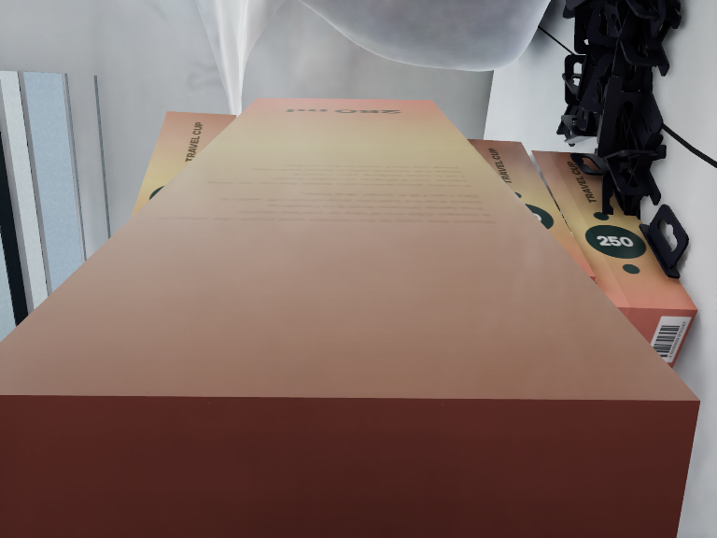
> What's the depth to the point at (88, 227) (cm)? Answer in a sentence.
The point at (88, 227) sits about 98.5 cm away.
> Looking at this photo, what's the depth of the point at (706, 307) (cm)? Tell me briefly.
Estimated at 43.1 cm.
> How far do you reckon the point at (88, 227) is from the point at (706, 307) (cm)? Answer in a sentence.
I get 77.8 cm.
> Depth reading at the point at (211, 472) (cm)? Tell me briefly.
Depth: 5.6 cm.
> Of the point at (347, 220) and the point at (654, 97), which sits deeper in the scene? Tell me briefly.
The point at (654, 97), by depth.
> Using depth, how far is the point at (295, 230) from the point at (654, 97) (cm)? Tell me briefly.
Around 46.7 cm, point to point.
> How far does the camera sit from the point at (295, 230) (cm)? Tell me briefly.
About 9.5 cm.
